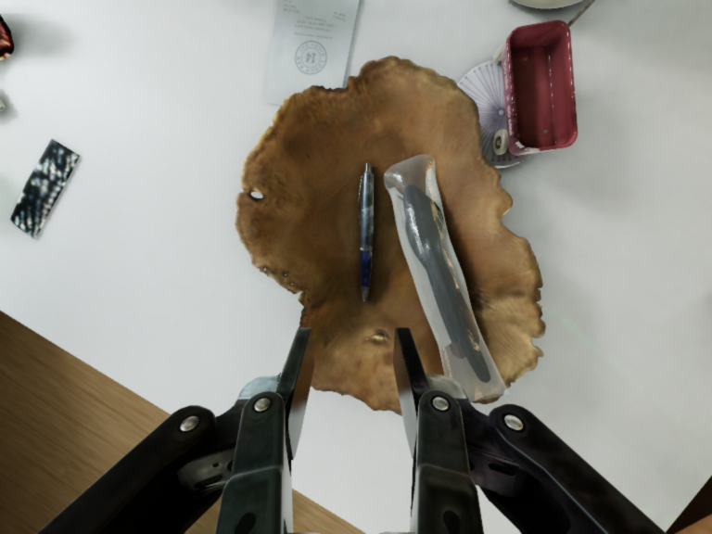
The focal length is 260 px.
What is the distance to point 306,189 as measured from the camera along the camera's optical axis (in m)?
0.253

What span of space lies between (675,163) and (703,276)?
0.118 metres

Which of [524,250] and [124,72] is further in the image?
[124,72]

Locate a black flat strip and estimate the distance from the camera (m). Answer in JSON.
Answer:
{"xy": [41, 182], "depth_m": 0.297}

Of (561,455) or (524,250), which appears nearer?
(561,455)

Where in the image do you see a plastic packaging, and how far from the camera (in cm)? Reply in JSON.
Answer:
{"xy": [415, 235], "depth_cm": 24.0}

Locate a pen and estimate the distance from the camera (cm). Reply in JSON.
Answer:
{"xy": [366, 218], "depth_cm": 25.7}

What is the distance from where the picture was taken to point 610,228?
0.269m

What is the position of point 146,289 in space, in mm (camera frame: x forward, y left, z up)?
(301, 240, -26)

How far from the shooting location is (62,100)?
0.292 m

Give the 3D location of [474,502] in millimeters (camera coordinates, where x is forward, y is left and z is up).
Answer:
(52, -23, -46)

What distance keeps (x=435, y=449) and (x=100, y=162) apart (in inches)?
16.32

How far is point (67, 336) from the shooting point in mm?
310

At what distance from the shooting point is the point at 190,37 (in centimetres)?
28.1

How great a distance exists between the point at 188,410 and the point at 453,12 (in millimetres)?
381

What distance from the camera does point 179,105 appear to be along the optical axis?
286 mm

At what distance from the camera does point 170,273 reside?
0.977 ft

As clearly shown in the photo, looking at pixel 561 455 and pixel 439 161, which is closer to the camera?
pixel 561 455

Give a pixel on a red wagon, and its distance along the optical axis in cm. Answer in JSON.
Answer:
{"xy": [547, 78], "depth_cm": 23.3}

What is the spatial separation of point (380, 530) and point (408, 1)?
1.881 ft

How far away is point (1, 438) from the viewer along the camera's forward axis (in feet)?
3.792
